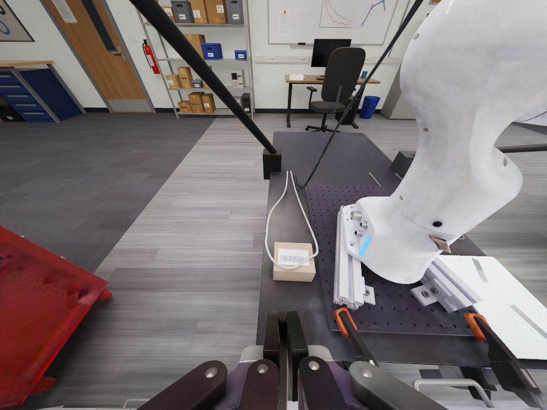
Question: I want to know how far the small carton at pixel [288, 254] is from the camera. (Unit: metres) Format: JSON
Answer: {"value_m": 0.372}

Question: Camera distance of the point at [440, 132]? (Unit: metres) Format: JSON
Answer: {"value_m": 0.184}

Question: Is the point at [352, 215] at less than 0.2 m from the camera? Format: JSON
Answer: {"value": false}

Question: How much distance separates the camera from the point at [209, 254]? (Unit: metres) Format: JSON
Answer: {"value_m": 1.206}

Question: Please report the distance between the lens and the point at [473, 65]. (Unit: metres) Format: JSON
Answer: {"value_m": 0.143}

Question: Is the point at [37, 257] or is the point at [253, 349] the farther one from the camera? Format: JSON
Answer: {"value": "point at [37, 257]"}

Question: Give me the depth of the point at [39, 392]. (Unit: metres) Format: JSON
Answer: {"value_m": 0.685}

